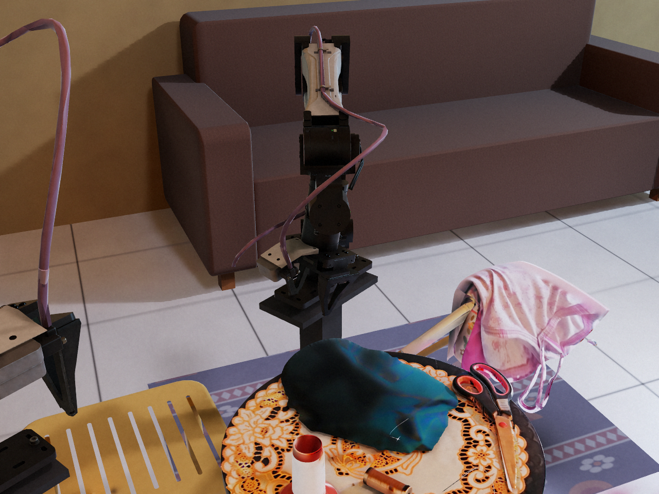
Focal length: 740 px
Give the depth of point <520, 397> relative to the camera. (Unit: feet) No need to be exact. Use a full sentence.
=> The distance between the camera and point <520, 397> comes out to 4 ft.
Give the depth of point <565, 305> relative to the camera. (Unit: feet) No need to be exact. Use a full sentence.
=> The distance between the camera and point <565, 305> comes out to 4 ft.
Give the depth of the small brown thread spool seen at <385, 480> relative to the camera. (Unit: feet) No need to be exact. Use a full sentence.
=> The distance between the camera and the small brown thread spool seen at <385, 480> comes out to 3 ft.
Give the depth of point <356, 245> relative to the camera. (Unit: feet) No need to be exact. Use a full sentence.
=> The distance between the camera and point <356, 245> comes out to 9 ft.
